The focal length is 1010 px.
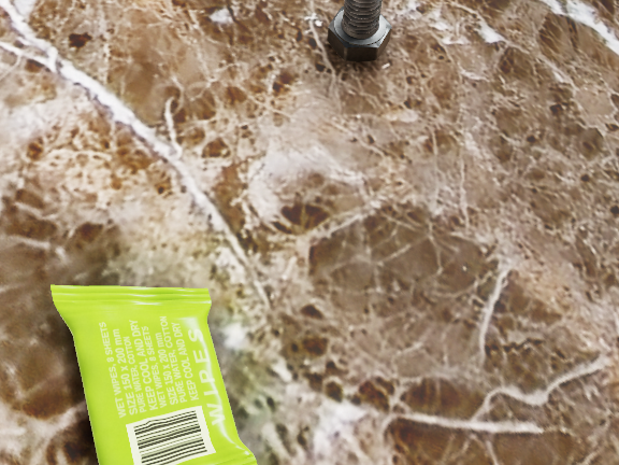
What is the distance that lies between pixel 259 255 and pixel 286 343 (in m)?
0.034

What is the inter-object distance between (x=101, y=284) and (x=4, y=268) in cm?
3.3

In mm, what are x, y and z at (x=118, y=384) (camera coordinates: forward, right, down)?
(303, -57, 46)

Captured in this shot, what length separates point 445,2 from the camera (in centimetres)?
40.6

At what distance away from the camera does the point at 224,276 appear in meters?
0.336

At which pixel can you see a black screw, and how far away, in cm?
(365,40), 38.1 cm

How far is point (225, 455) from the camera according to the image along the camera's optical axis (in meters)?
0.295

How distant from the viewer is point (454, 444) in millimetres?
309

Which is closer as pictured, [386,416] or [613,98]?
[386,416]

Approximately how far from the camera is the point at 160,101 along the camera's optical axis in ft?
1.225

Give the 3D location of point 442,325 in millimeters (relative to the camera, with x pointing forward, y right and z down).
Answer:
(330, 43, 30)

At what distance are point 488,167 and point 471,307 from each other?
58mm

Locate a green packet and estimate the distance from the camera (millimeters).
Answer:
(141, 349), 309 millimeters

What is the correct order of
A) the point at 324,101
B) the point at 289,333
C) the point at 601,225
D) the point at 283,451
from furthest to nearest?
the point at 324,101 → the point at 601,225 → the point at 289,333 → the point at 283,451

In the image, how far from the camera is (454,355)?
0.324 metres

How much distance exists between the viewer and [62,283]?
0.332 meters

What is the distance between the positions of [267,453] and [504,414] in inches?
2.95

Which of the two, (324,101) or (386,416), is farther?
(324,101)

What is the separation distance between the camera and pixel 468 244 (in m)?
0.347
